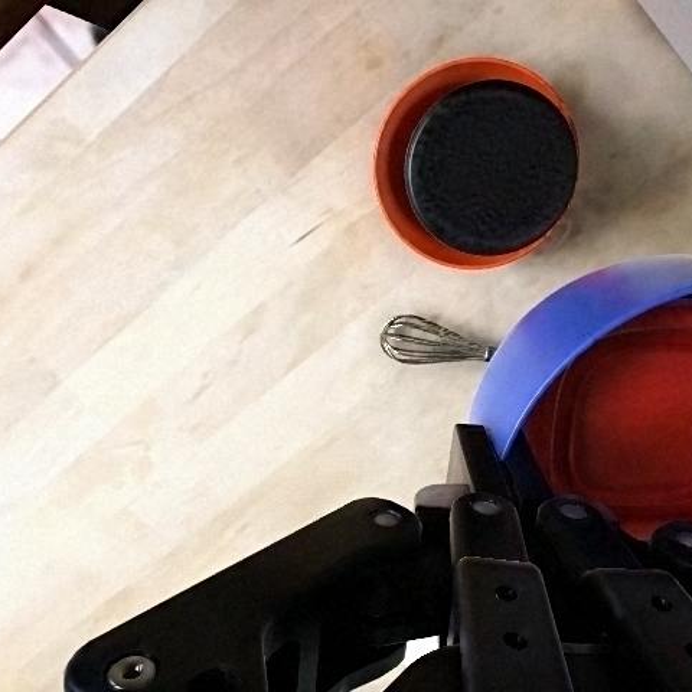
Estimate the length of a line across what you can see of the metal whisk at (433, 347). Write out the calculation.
Actual span ≈ 4.5 cm
Edges: (381, 330), (476, 361)
Span in pixels = √((476 − 381)² + (361 − 330)²) = 100 px
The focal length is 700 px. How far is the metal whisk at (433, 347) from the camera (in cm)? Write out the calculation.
Depth = focal length × actual span ÷ span in pixels = 700 × 4.5 ÷ 100 = 31.5 cm
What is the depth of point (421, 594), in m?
0.116
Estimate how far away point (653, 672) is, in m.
0.082
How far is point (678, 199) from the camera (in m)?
0.305
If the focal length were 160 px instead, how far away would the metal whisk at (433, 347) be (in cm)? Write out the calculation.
Depth = focal length × actual span ÷ span in pixels = 160 × 4.5 ÷ 100 = 7.2 cm
